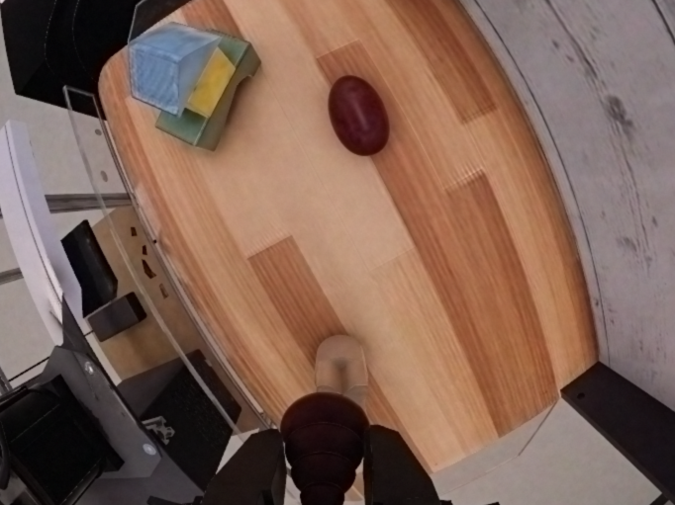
The left-right offset of the yellow block @ 206,98 with respect to the end effector is 0.056 m to the left.
The remaining forward travel before the fingers are even with the yellow block @ 206,98 is 0.050 m.
Lining up the fingers on the dark red egg means moving them 0.012 m to the right and 0.127 m up.
In the end effector frame, the vertical misalignment between the approach axis and the blue-grey block @ 152,69 is 0.141 m up.
From the hand's current position, the blue-grey block @ 152,69 is to the left.
The dark red egg is at a depth of 0.167 m.
